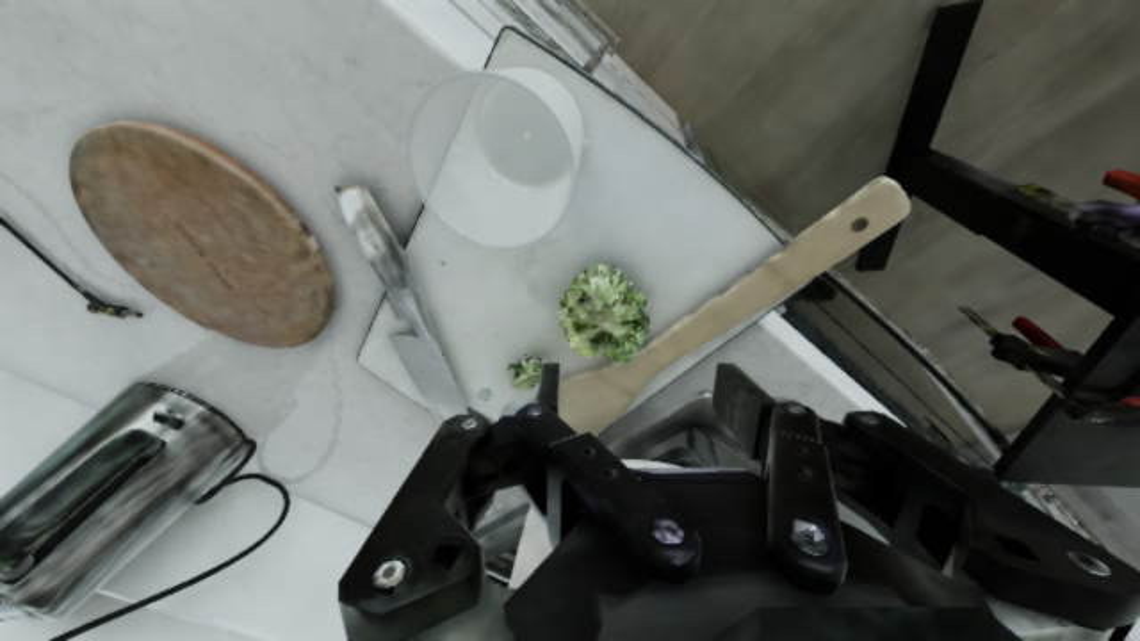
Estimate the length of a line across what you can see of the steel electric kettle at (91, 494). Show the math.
True span ~ 12.7 cm
Opposite edges: (51, 450), (141, 550)
Span in pixels = sqrt((141 - 51)**2 + (550 - 450)**2) = 135 px
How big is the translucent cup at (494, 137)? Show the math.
True span ~ 6.9 cm
Opposite edges: (494, 69), (494, 251)
Span in pixels = 251 - 69 = 182 px
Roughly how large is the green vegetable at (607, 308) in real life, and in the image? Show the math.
True span ~ 5.5 cm
Opposite edges: (584, 355), (625, 274)
Span in pixels = sqrt((625 - 584)**2 + (355 - 274)**2) = 91 px
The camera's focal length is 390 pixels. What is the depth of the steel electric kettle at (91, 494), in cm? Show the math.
Distance = focal length * true span / span in pixels = 390 * 12.7 / 135 = 36.7 cm
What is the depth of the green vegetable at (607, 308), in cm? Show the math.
Distance = focal length * true span / span in pixels = 390 * 5.5 / 91 = 23.6 cm
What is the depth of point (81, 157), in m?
0.254
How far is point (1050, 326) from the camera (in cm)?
122.3
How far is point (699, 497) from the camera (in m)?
0.089
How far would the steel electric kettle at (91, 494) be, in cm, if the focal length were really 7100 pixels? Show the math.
Distance = focal length * true span / span in pixels = 7100 * 12.7 / 135 = 667.9 cm
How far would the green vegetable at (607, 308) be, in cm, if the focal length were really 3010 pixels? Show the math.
Distance = focal length * true span / span in pixels = 3010 * 5.5 / 91 = 181.9 cm
